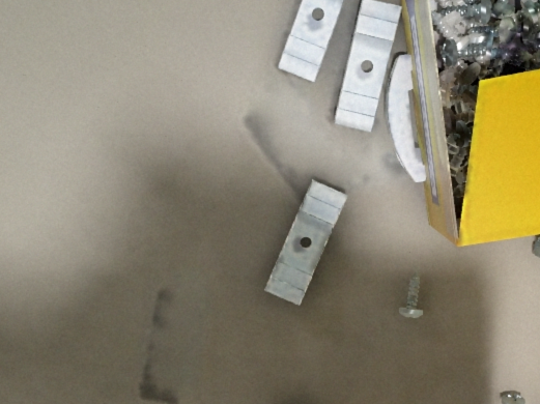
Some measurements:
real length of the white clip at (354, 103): 1.2 in
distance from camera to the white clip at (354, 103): 8.3 in
